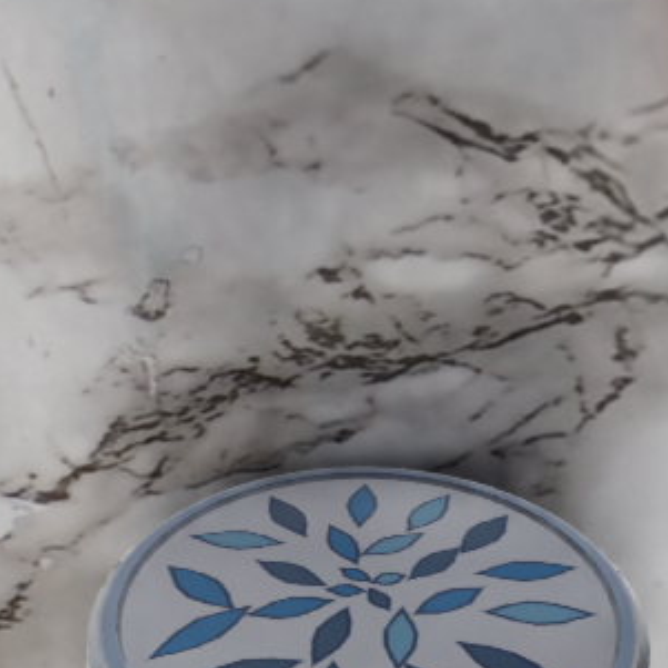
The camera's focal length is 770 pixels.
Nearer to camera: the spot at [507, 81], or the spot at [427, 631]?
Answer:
the spot at [427, 631]
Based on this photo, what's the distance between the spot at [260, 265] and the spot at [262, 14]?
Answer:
about 3.9 cm
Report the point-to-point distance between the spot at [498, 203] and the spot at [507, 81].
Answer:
about 1.9 cm
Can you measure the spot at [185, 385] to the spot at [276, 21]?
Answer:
about 6.0 cm
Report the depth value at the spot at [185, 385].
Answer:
about 12.9 cm
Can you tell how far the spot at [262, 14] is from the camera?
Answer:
about 11.4 cm
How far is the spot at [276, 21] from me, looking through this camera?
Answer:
about 11.4 cm
